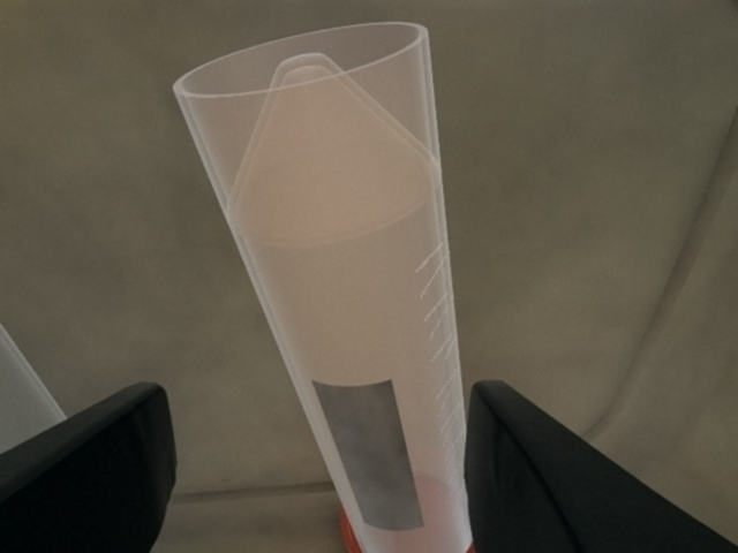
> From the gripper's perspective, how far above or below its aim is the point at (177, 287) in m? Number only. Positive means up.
0.025
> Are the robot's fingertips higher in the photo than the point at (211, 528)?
yes
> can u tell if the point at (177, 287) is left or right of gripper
left
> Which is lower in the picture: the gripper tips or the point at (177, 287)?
the gripper tips
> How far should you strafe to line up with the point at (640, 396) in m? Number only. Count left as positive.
-0.077
